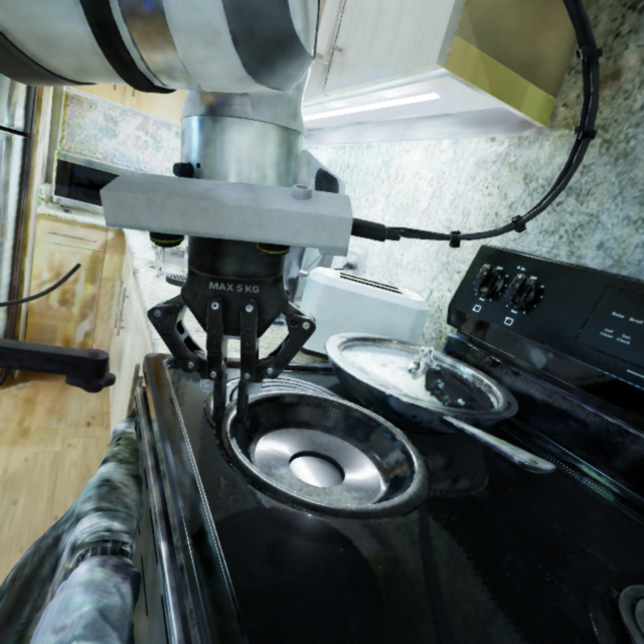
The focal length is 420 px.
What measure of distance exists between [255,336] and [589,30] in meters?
0.272

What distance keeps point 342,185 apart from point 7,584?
47.2 centimetres

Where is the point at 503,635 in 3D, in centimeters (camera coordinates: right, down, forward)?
(13.6, 23.4, 31.3)

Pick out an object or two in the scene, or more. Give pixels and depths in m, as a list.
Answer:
- frying pan [524,458]: 0.350 m
- grey towel [108,572]: 0.332 m
- cupboard [378,34]: 0.808 m
- pan lid [463,396]: 0.614 m
- stove knob [523,290]: 0.695 m
- drip pan [359,477]: 0.368 m

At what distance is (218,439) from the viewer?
321mm

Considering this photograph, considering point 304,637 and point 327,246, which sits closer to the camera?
point 327,246

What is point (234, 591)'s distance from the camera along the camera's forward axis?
291mm

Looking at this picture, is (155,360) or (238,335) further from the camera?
(155,360)

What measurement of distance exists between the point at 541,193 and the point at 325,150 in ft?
3.266

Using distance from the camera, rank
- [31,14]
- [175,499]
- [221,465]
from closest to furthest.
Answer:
[31,14] → [175,499] → [221,465]

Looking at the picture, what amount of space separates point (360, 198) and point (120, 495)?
3.765 feet

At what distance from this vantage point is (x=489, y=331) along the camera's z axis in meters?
0.754

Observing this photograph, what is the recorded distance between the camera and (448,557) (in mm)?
376

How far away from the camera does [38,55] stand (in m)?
0.205

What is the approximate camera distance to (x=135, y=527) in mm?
408

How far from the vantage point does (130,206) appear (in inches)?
8.60

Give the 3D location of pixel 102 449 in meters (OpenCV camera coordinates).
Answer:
(-0.932, 0.539, 1.772)

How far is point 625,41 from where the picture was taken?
690mm
